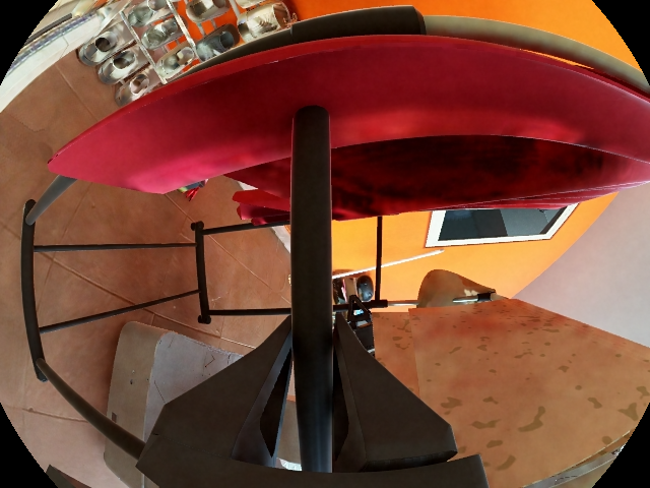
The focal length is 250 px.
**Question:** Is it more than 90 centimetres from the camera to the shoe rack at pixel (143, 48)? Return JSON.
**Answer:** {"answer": false}

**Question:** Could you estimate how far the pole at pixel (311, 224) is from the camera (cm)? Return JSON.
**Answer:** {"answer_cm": 8.7}

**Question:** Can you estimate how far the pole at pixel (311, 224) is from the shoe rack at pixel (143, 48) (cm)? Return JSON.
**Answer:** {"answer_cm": 82.2}

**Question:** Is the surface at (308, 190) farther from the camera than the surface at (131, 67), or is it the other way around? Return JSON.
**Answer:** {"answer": "surface at (131, 67)"}

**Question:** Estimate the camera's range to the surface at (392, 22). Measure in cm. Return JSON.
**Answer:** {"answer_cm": 7.9}

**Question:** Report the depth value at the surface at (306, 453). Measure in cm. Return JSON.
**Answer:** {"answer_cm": 8.3}

